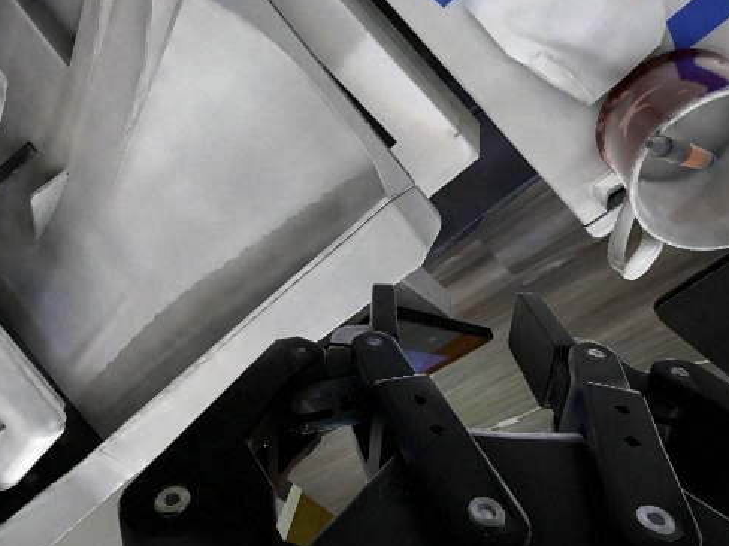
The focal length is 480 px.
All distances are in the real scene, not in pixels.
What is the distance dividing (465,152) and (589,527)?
300 mm

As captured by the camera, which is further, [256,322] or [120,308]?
[120,308]

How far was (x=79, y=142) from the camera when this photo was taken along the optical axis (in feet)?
0.892

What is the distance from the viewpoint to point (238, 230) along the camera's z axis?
0.256 metres

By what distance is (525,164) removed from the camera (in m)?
0.528

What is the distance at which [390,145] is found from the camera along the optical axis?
1.160ft

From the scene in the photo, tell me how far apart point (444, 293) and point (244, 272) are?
287mm

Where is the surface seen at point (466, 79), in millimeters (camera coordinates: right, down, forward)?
(72, -135, 333)

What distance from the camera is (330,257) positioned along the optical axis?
216 millimetres

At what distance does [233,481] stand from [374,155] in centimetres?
15.8

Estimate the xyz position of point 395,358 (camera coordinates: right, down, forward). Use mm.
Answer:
(7, 21, 115)

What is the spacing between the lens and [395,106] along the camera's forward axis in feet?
1.109

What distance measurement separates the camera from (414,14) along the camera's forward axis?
317 millimetres

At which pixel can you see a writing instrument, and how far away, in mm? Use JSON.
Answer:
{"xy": [667, 148], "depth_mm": 233}

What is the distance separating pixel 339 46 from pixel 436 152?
99mm

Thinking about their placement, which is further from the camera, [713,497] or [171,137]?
[171,137]

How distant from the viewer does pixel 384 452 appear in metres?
0.102

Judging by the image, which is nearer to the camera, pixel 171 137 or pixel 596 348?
pixel 596 348
